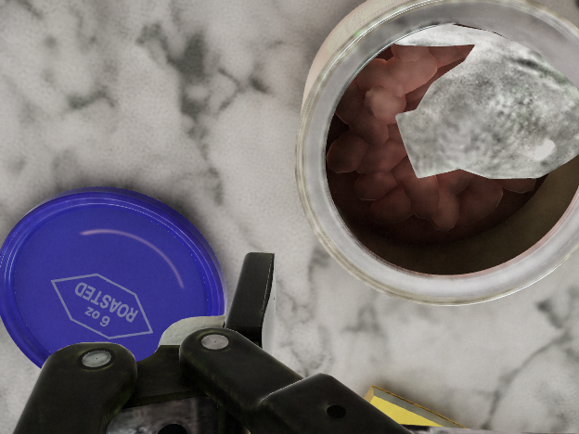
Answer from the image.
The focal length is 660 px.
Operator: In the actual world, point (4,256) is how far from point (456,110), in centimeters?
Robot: 17 cm
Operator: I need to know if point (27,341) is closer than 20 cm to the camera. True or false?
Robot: false
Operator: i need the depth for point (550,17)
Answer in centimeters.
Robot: 16 cm
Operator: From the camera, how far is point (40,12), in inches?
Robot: 9 in
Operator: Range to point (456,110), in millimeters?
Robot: 177 mm
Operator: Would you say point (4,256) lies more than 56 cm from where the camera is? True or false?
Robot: false
